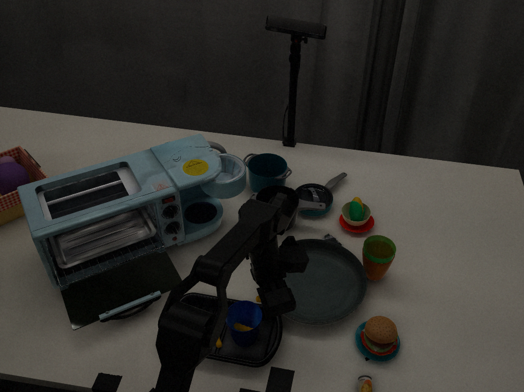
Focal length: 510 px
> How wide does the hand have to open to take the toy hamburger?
0.08 m or so.
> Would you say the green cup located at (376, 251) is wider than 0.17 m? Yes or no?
No.
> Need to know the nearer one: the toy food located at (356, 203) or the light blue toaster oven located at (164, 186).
I'd say the light blue toaster oven.
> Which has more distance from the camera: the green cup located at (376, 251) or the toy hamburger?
The green cup is the more distant one.
